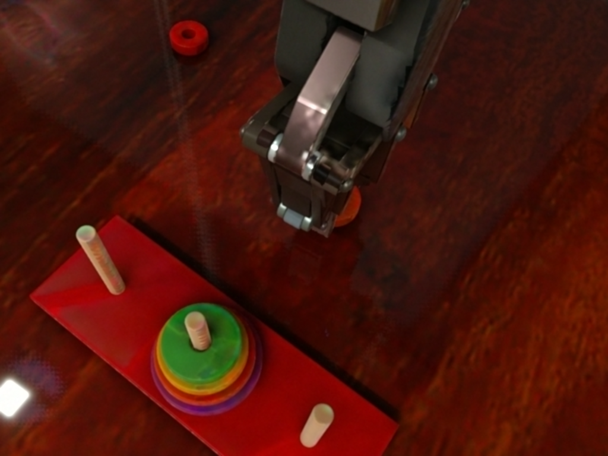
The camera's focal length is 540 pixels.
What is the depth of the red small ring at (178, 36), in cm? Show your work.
Real size ≈ 2.5 cm
Edges: (171, 41), (207, 35)
Apparent size = √((207 - 171)² + (41 - 35)²) = 36 px
Distance from the camera = focal length · real size / apparent size = 540 · 2.5 / 36 = 37.5 cm
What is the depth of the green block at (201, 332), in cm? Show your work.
Real size ≈ 3.5 cm
Edges: (201, 303), (201, 384)
Apparent size = 384 - 303 = 81 px
Distance from the camera = focal length · real size / apparent size = 540 · 3.5 / 81 = 23.3 cm
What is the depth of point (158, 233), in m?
0.302
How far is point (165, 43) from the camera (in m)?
0.370
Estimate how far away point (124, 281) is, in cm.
27.6
